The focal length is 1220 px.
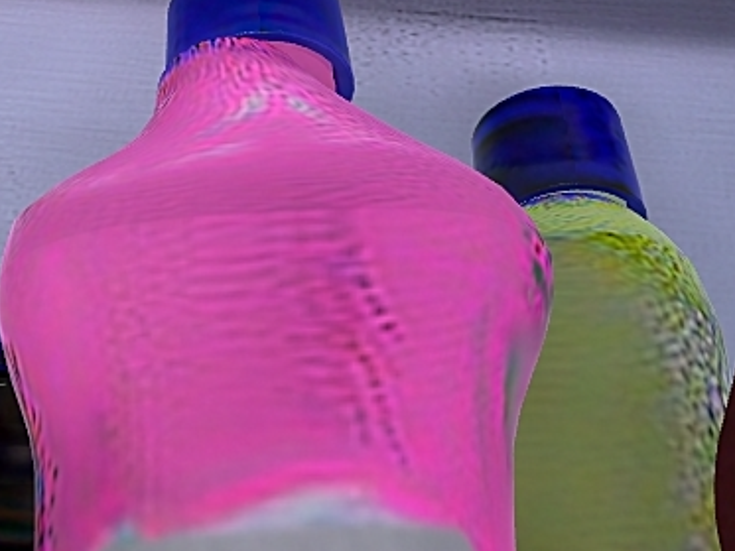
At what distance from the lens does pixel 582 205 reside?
230mm

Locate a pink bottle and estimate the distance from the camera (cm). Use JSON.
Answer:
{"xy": [316, 416], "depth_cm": 14.9}

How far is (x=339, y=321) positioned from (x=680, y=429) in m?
0.07

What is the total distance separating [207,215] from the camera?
16.0cm

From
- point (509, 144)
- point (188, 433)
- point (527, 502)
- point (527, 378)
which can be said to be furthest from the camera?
point (509, 144)

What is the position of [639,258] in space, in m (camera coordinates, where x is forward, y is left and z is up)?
(0.218, -0.047, 0.003)

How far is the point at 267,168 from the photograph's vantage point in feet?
0.56

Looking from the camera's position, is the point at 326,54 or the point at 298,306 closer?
the point at 298,306

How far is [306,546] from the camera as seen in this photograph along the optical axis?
141 mm

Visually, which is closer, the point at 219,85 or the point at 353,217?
the point at 353,217

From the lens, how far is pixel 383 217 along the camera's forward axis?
0.16 m

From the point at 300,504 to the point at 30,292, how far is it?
0.05 m

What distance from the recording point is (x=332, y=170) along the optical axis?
17.1 centimetres

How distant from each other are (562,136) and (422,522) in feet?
0.37

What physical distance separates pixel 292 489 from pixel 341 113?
6.4 cm

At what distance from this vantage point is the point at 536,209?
0.23 m

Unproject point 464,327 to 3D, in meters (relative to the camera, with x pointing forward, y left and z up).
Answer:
(0.159, -0.012, -0.007)

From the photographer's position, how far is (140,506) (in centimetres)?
14.3
